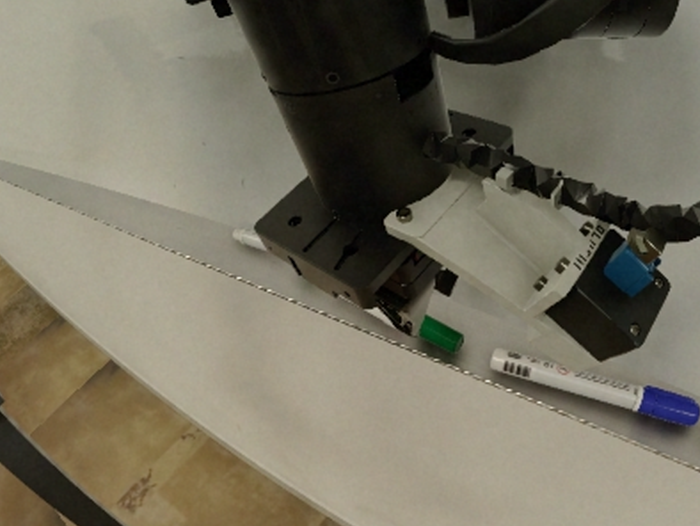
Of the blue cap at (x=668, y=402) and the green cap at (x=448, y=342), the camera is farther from the green cap.
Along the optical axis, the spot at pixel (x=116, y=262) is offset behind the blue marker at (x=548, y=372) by 594mm.
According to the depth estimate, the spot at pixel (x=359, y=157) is 147mm from the camera.
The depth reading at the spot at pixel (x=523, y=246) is 151mm.
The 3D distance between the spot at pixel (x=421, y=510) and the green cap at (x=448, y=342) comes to 509mm.
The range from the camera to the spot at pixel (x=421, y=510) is 665mm.
